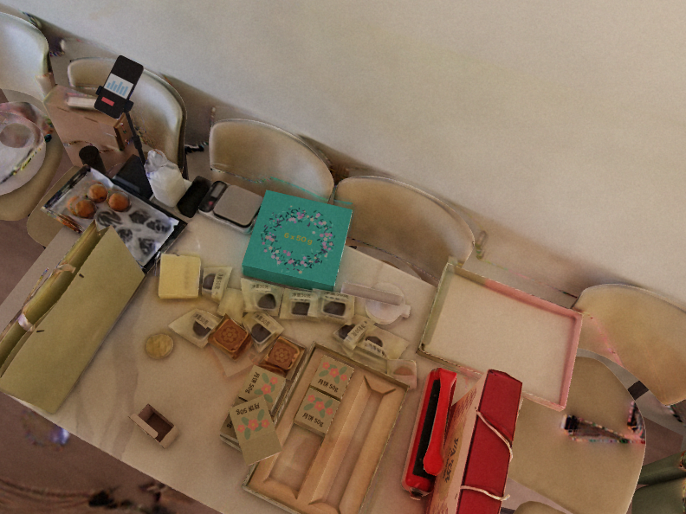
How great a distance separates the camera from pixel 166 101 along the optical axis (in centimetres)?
197.6

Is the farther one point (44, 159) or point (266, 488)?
point (44, 159)

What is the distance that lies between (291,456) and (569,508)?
90.1 cm

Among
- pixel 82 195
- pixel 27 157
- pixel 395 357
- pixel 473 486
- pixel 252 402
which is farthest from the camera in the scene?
pixel 27 157

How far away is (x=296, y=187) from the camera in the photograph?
6.566 ft

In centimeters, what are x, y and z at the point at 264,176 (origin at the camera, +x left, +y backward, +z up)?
(26.0, -205.9, 26.6)

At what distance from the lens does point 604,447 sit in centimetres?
197.9

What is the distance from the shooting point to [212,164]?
6.712ft

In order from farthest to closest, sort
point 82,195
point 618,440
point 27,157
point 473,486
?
point 27,157 > point 618,440 > point 82,195 > point 473,486

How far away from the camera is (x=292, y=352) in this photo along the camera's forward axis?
65.90 inches

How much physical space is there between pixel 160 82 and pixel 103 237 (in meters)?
0.75

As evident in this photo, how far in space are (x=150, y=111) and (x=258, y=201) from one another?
0.53 meters

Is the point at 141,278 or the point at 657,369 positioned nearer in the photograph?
the point at 141,278

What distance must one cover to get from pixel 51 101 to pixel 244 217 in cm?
74.1

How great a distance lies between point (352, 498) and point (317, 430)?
17.9 cm

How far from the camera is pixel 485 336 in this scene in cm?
178.2

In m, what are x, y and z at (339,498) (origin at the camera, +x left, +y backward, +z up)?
(0.010, -1.553, -0.588)

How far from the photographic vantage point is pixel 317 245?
1784 mm

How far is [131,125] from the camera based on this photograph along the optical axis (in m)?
1.73

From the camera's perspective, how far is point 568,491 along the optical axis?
6.271ft

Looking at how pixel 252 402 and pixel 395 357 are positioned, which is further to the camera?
pixel 395 357

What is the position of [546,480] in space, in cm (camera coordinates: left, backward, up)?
(-61.3, -191.9, -67.2)

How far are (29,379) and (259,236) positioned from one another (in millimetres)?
678
